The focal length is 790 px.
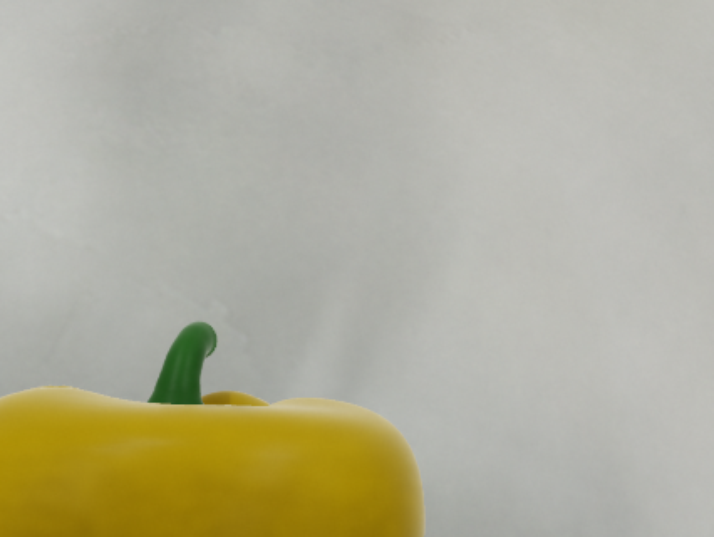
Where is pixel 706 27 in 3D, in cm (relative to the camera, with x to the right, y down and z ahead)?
(17.9, -12.0, 36.0)

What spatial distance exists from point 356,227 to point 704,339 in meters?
0.137

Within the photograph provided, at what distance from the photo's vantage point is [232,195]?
269 mm

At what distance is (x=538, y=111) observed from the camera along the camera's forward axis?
12.24 inches

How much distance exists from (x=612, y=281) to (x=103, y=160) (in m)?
0.189

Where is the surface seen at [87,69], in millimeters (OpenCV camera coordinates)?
(-101, -79, 286)

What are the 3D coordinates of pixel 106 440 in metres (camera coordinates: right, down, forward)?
(-0.030, 0.021, 0.089)

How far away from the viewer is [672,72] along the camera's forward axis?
1.110 ft

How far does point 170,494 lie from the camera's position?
0.086 m

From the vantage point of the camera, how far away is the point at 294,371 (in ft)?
0.802

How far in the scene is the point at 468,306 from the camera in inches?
10.45

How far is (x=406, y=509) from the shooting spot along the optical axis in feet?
0.348

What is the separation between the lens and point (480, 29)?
1.073 ft

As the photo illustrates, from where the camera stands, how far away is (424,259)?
0.888 ft
